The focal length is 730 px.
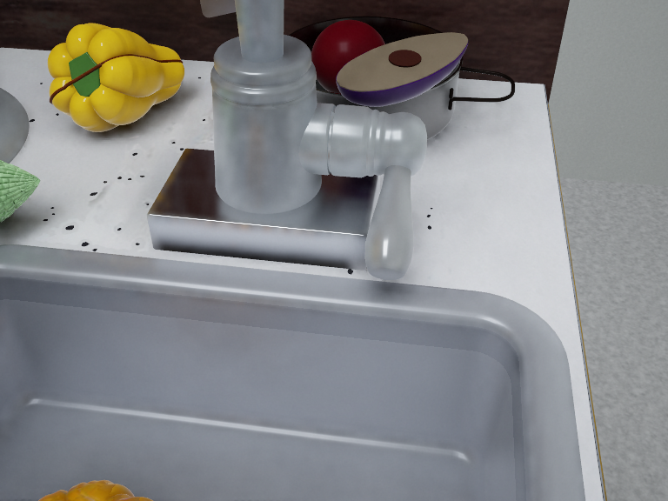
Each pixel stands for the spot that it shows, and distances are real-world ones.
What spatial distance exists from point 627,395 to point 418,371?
0.687 meters

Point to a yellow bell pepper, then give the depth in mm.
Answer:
(94, 69), 323 mm

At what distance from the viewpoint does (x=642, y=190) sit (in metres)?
1.190

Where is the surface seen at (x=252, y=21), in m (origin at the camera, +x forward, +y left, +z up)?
(0.237, 0.026, 0.074)

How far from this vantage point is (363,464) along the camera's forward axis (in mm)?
284

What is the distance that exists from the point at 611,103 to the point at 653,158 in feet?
0.416

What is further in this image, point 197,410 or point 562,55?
point 562,55

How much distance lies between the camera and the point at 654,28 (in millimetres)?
1042

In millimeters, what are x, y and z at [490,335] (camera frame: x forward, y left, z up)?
(250, -53, -29)

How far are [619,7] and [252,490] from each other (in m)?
0.972

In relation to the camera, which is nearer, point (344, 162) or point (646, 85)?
point (344, 162)

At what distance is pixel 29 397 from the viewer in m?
0.307

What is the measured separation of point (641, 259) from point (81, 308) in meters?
0.948

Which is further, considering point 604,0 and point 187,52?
point 604,0

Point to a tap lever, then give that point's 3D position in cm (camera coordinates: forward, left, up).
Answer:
(397,254), at (24.3, -2.1, -0.1)

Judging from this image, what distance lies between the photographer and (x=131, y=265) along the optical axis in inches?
10.61

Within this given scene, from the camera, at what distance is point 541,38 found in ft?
1.221

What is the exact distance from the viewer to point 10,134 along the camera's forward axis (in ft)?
1.097

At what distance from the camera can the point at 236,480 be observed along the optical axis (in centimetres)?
27.9
